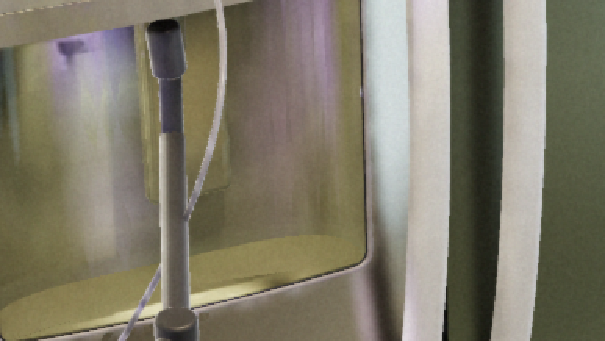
(1) 4 feet — is the spot at (x=471, y=238) closer than that to the camera? (Y/N)
Solution: N
(2) 17 feet — is the spot at (x=536, y=210) closer than that to the camera? (Y/N)
Solution: Y
(3) 6 feet — is the spot at (x=13, y=69) closer than that to the camera? (Y/N)
Solution: N
(4) 6 feet — is the spot at (x=574, y=338) closer than that to the camera? (Y/N)
Solution: N
(5) 21 feet — is the spot at (x=432, y=60) closer than that to the camera? (Y/N)
Solution: Y
(6) 17 feet — is the spot at (x=32, y=315) closer than that to the camera? (Y/N)
Solution: Y
(7) Find the depth of the spot at (x=288, y=160). Roughly is fine. Don't use digits.
Solution: Nine feet
